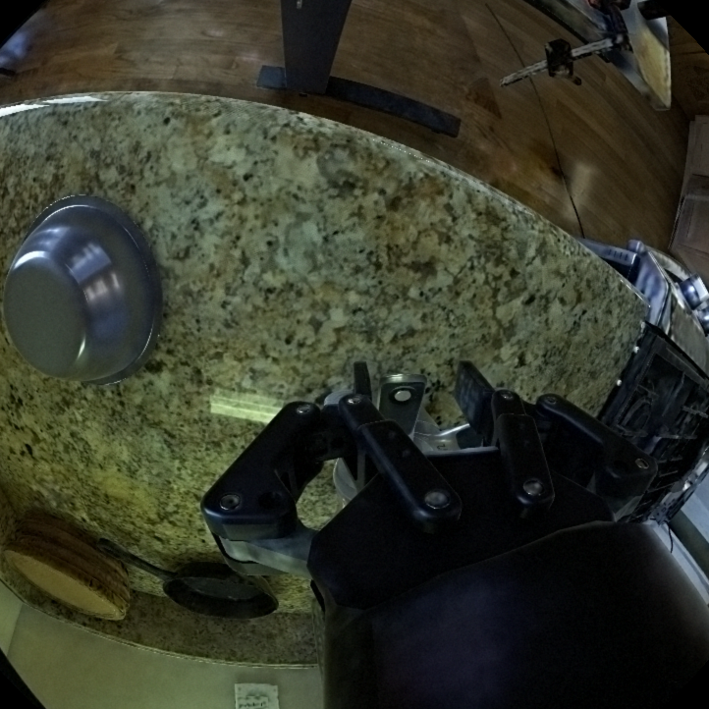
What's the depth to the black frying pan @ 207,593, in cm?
approx. 35 cm

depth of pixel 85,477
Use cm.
approx. 23 cm

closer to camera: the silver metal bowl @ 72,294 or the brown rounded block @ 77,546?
the silver metal bowl

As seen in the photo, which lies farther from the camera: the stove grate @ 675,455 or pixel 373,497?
the stove grate @ 675,455

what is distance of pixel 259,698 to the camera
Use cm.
approx. 27 cm

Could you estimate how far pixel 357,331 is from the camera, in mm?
approx. 217 mm

